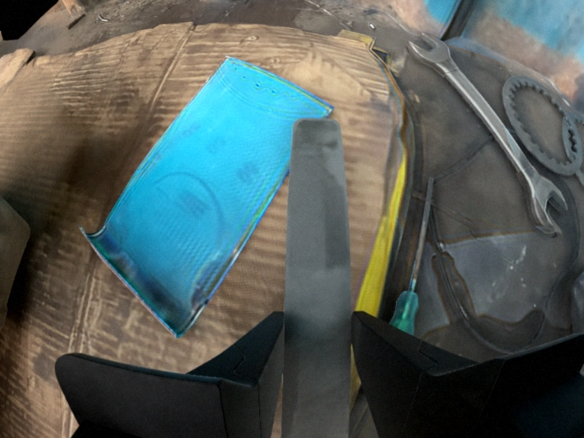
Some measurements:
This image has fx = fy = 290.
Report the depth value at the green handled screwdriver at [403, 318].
14.9 cm.
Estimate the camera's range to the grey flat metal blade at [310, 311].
10.6 cm.
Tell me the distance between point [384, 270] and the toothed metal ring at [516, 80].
26.2 cm.
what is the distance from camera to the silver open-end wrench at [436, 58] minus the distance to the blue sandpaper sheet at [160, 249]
5.7 cm.
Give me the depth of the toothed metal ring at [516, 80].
22.1 cm.
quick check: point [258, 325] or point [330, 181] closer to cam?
Point [258, 325].
